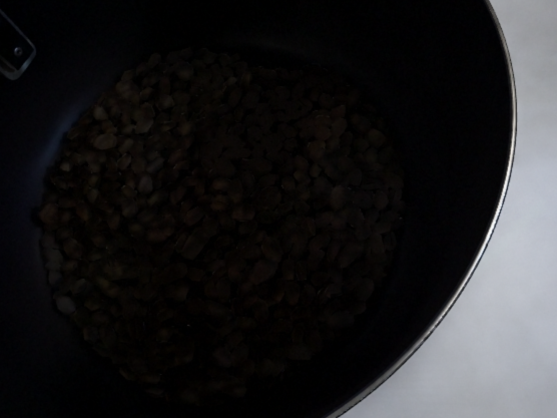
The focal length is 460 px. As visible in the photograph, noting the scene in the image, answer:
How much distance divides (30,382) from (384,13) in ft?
0.770

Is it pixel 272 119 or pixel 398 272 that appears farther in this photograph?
pixel 272 119

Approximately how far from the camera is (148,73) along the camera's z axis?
0.285m

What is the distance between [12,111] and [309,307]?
0.191 m

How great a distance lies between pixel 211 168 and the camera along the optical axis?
0.255 m

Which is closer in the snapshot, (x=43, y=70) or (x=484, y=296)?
(x=484, y=296)

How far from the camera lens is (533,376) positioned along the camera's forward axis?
20.5 cm

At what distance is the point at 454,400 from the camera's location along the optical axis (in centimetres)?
20.6

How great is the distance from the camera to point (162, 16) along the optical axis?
277mm

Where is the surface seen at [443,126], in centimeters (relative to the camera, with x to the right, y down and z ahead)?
(7.7, -3.9, 21.6)

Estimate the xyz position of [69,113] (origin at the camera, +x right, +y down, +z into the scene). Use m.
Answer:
(-0.127, -0.058, 0.279)

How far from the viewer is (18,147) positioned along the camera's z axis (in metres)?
0.259

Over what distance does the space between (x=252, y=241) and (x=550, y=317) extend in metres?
0.145

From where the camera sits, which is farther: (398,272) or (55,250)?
(55,250)

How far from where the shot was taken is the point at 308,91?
0.269 metres

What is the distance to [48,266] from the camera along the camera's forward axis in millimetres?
248

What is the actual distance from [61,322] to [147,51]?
0.550ft
